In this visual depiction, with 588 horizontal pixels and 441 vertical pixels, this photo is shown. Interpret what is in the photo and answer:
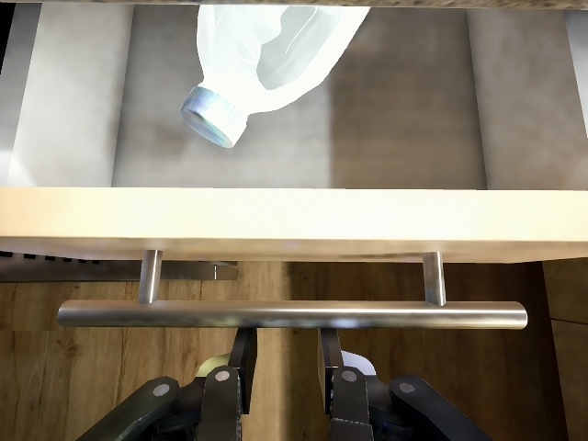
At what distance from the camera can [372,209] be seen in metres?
0.105

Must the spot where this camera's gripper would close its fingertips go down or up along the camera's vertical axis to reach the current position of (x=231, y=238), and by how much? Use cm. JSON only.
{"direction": "up", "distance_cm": 5.1}

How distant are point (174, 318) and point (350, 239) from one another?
8.6 centimetres

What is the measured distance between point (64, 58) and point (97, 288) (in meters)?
0.911

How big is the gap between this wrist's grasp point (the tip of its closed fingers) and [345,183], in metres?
0.096

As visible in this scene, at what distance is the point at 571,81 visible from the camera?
134 mm

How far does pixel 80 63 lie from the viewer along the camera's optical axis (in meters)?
0.165

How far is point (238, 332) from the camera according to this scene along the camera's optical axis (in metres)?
0.138

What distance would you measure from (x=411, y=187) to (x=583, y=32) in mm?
101

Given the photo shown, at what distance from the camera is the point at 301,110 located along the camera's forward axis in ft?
0.665

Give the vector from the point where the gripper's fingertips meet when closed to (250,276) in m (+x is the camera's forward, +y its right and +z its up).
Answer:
(0.748, -0.126, -0.107)

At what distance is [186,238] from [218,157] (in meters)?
0.105

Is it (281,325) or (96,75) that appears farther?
(96,75)

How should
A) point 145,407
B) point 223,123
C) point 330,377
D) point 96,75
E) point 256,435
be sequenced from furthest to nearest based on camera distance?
point 256,435
point 96,75
point 223,123
point 330,377
point 145,407

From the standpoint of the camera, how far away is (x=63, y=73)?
153 millimetres

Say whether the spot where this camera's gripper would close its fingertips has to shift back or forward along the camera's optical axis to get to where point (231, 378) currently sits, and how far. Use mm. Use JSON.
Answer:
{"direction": "back", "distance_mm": 48}

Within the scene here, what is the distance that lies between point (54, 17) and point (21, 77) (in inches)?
1.52

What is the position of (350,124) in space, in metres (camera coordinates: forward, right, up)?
(0.201, 0.037, 0.063)

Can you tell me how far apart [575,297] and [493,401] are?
0.358m

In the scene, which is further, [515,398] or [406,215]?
[515,398]

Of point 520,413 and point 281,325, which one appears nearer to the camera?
point 281,325

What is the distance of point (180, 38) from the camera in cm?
21.4

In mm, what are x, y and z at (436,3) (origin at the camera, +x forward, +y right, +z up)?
(104, 48, 74)

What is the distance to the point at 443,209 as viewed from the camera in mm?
104

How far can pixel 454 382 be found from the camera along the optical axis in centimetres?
84.9

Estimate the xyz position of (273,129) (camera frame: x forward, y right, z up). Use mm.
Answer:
(200, -14, 60)

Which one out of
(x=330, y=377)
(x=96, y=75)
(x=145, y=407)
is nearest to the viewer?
(x=145, y=407)
